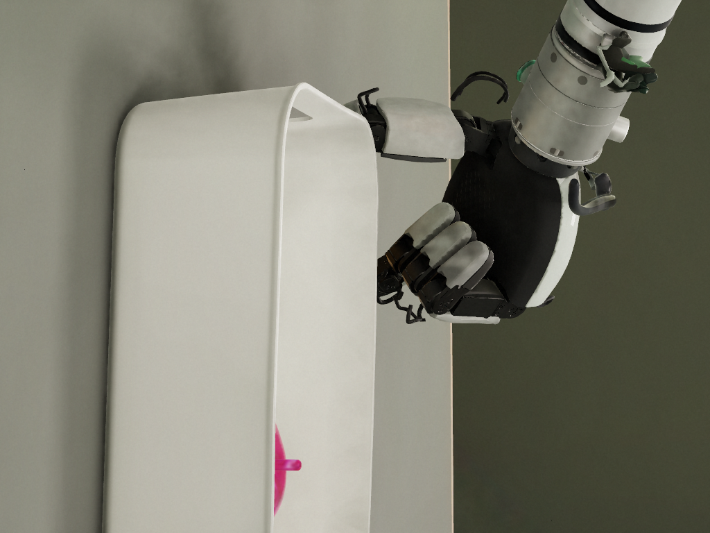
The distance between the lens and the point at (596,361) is 244 centimetres.
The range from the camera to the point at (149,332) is 121 centimetres.
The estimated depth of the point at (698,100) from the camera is 239 centimetres.
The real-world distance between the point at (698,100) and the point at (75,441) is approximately 133 centimetres.
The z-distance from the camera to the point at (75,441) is 118 centimetres.
